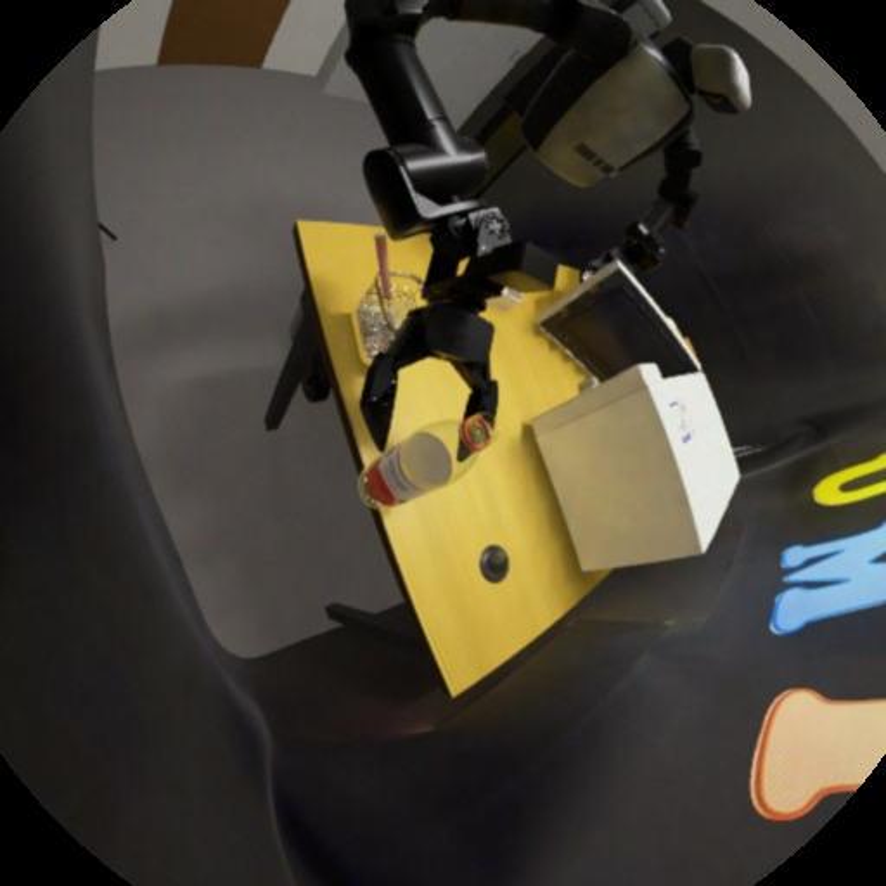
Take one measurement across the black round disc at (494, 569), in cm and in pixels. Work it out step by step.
Actual size ≈ 5.9 cm
Opposite edges: (494, 545), (494, 583)
Size in pixels = 583 - 545 = 38 px
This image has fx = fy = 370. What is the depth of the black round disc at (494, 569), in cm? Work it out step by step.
Distance from the camera = focal length · actual size / size in pixels = 370 · 5.9 / 38 = 57.4 cm
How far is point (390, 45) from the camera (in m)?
0.232
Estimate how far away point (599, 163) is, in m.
0.544
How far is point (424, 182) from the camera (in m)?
0.302
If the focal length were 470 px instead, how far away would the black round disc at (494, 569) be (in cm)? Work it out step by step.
Distance from the camera = focal length · actual size / size in pixels = 470 · 5.9 / 38 = 73.0 cm
